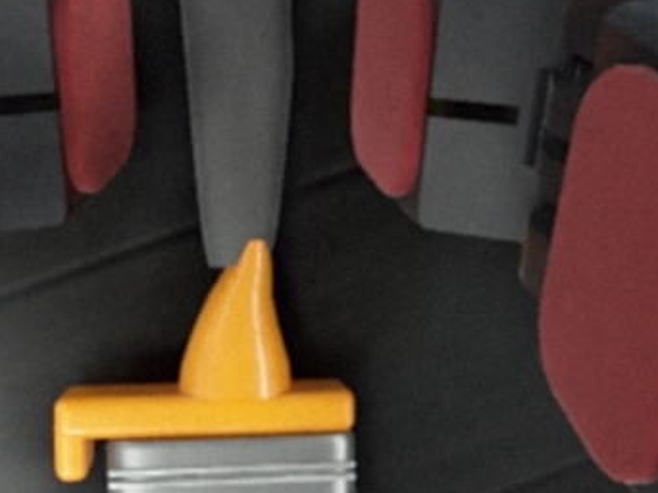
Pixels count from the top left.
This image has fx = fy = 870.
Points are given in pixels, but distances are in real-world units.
Measured point to point, pixel 226,465 and pixel 74,160 are 71 mm apart.
Judging by eye, pixel 264,62 is 169 mm from the camera.
In this image, the depth of pixel 226,465 is roughly 168 mm.
